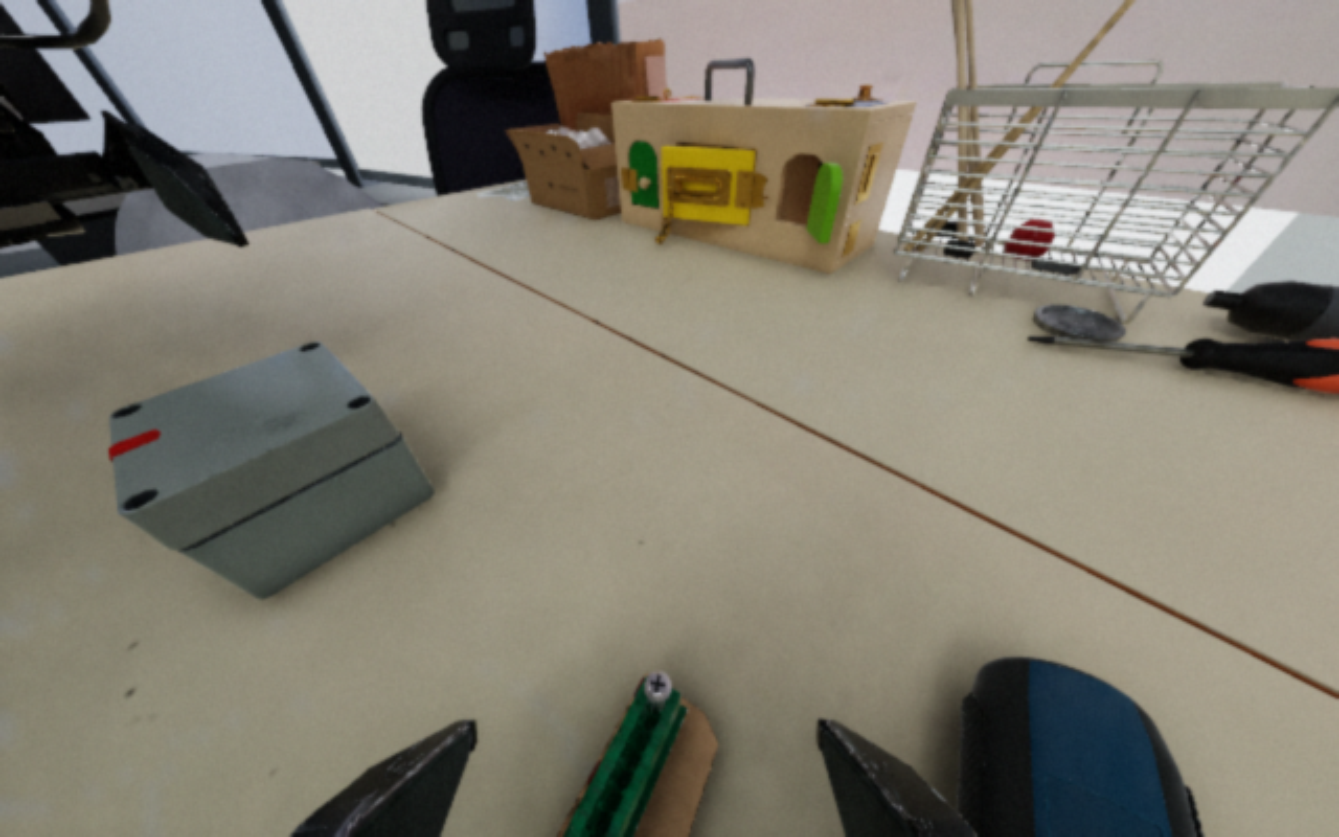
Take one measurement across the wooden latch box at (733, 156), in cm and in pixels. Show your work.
True span: about 31.4 cm
Opposite edges: (615, 135), (890, 184)
Span in pixels = sqrt((890 - 615)^2 + (184 - 135)^2) = 279 px
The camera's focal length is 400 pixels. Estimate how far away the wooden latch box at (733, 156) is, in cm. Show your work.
Depth = focal length * true span / span in pixels = 400 * 31.4 / 279 = 45.0 cm
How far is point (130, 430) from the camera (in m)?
0.15
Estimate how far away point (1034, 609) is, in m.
0.15
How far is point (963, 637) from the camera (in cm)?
14.6
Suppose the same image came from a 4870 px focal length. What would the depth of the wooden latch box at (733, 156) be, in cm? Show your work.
Depth = focal length * true span / span in pixels = 4870 * 31.4 / 279 = 548.1 cm
